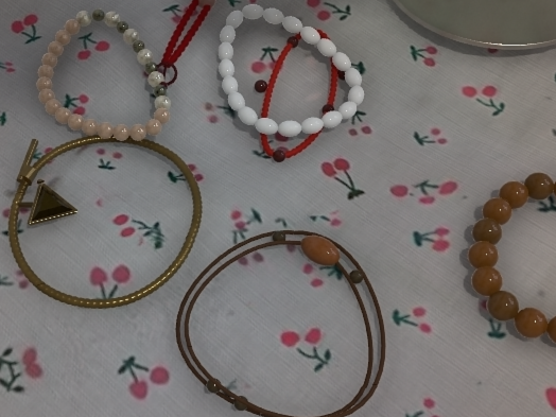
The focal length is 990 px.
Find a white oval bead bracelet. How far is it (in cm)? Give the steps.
Pixel: (235, 20)
Edge pixels: (221, 43), (352, 116)
Size in the image = sqrt((352 - 221)^2 + (116 - 43)^2) = 150 px
Real size: about 6.4 cm
Depth = focal length * real size / size in the image = 990 * 6.4 / 150 = 42.2 cm
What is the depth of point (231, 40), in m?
0.426
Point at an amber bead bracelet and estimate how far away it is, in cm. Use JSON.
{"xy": [540, 188], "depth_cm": 36.8}
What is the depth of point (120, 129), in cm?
39.2
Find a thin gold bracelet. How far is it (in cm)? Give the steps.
Pixel: (41, 213)
Edge pixels: (11, 201), (195, 240)
Size in the image = sqrt((195 - 11)^2 + (240 - 201)^2) = 188 px
Real size: about 7.2 cm
Depth = focal length * real size / size in the image = 990 * 7.2 / 188 = 37.9 cm
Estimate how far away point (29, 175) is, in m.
0.379
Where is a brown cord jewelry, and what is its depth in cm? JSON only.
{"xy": [330, 253], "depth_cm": 36.0}
